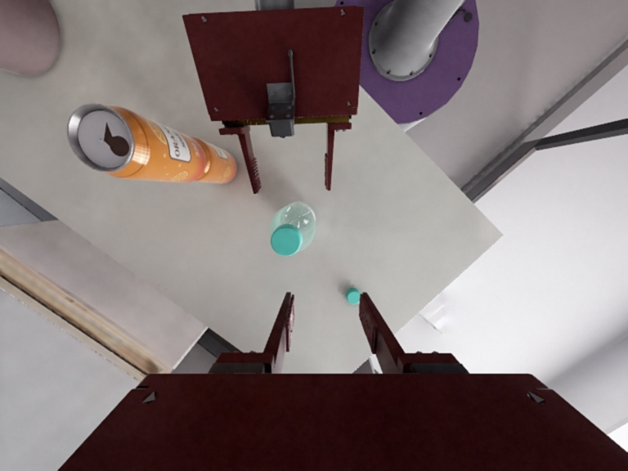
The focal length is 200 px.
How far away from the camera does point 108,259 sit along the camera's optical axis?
1.893 feet

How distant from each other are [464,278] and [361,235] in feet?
4.037

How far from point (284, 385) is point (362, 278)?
399 millimetres

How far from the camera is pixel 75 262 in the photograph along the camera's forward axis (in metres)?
0.511

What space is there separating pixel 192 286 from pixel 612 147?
211.5 cm

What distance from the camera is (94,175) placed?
410mm

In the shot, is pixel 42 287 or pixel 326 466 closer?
pixel 326 466

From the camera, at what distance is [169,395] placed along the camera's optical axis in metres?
0.076

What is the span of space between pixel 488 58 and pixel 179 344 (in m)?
1.783

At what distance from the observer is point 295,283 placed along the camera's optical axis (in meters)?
0.460

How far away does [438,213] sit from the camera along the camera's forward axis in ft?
1.400

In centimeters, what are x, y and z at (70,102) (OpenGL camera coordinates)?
(-45.5, 24.9, -38.3)

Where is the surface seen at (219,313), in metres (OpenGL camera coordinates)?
(-0.220, -0.182, -0.475)

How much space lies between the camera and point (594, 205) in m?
1.193

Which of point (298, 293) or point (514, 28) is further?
point (514, 28)

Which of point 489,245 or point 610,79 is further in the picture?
point 610,79

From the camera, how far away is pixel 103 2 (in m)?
0.350

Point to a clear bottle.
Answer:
(303, 218)
